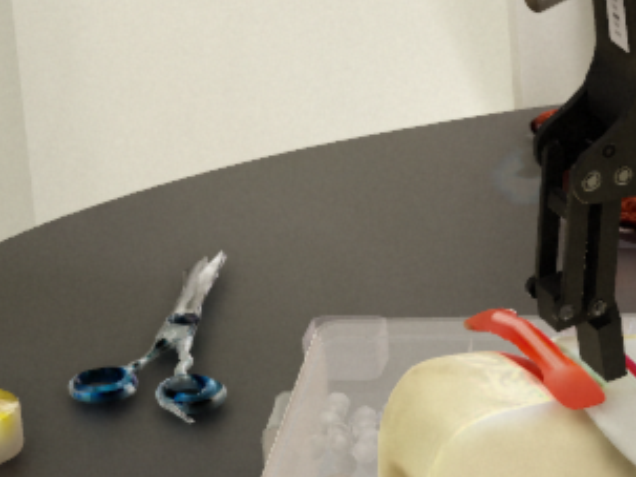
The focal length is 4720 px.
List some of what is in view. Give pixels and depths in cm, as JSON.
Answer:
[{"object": "scissors", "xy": [187, 301], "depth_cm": 192.2}]

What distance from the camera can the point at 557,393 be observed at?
1421 millimetres

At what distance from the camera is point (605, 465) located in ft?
4.595

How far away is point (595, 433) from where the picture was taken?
1.411 m

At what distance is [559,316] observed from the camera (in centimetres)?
133.8

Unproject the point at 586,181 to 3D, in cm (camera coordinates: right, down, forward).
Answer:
(7.5, -1.6, 131.8)

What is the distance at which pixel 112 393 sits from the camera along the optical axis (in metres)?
1.839

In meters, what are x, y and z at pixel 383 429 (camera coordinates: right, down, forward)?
(0.020, 0.059, 1.458)

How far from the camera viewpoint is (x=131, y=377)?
1851 millimetres

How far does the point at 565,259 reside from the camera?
1.332 m

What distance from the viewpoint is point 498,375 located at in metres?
1.447
